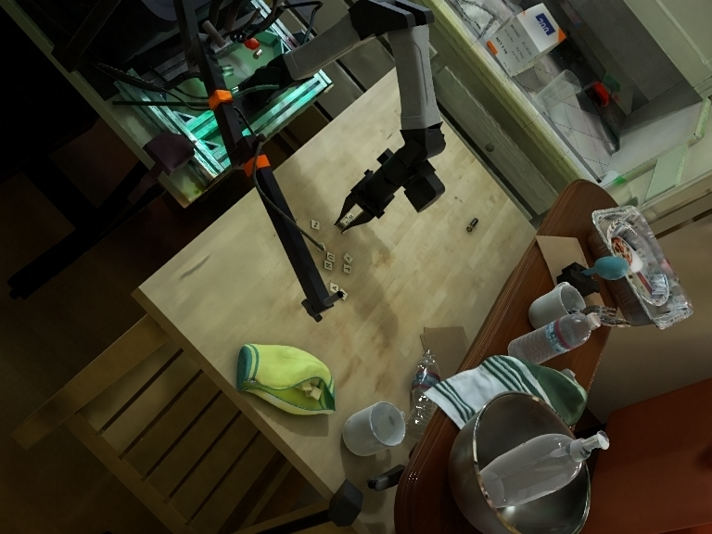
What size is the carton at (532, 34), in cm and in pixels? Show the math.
Real size ≈ 22.7 cm
Endpoints: (497, 58), (554, 20)
Size in pixels = √((554 - 497)² + (58 - 20)²) = 69 px
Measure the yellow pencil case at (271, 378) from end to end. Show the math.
Real size ≈ 18.0 cm
Endpoints: (236, 377), (333, 381)
Size in pixels = √((333 - 236)² + (381 - 377)²) = 97 px
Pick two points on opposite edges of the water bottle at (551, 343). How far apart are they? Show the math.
Real size ≈ 6.0 cm
Endpoints: (543, 326), (557, 354)
Size in pixels = √((557 - 543)² + (354 - 326)²) = 31 px
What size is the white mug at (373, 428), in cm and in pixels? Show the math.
Real size ≈ 11.7 cm
Endpoints: (343, 439), (404, 417)
Size in pixels = √((404 - 343)² + (439 - 417)²) = 65 px
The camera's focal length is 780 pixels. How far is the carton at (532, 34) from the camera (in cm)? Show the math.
Depth = focal length × real size / size in pixels = 780 × 22.7 / 69 = 256.6 cm
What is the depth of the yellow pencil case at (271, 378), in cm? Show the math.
Depth = focal length × real size / size in pixels = 780 × 18.0 / 97 = 144.7 cm
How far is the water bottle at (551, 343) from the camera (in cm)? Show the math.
Depth = focal length × real size / size in pixels = 780 × 6.0 / 31 = 151.0 cm
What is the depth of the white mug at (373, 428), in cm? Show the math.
Depth = focal length × real size / size in pixels = 780 × 11.7 / 65 = 140.4 cm
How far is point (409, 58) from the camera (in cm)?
140.4
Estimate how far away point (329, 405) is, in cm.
141.6
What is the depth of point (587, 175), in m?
2.518
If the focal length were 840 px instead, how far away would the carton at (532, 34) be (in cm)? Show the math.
Depth = focal length × real size / size in pixels = 840 × 22.7 / 69 = 276.3 cm
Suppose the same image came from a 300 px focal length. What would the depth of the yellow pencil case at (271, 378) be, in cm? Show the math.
Depth = focal length × real size / size in pixels = 300 × 18.0 / 97 = 55.7 cm
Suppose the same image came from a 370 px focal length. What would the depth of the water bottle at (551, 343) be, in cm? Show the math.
Depth = focal length × real size / size in pixels = 370 × 6.0 / 31 = 71.6 cm
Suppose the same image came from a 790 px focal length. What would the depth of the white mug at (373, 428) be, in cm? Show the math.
Depth = focal length × real size / size in pixels = 790 × 11.7 / 65 = 142.2 cm
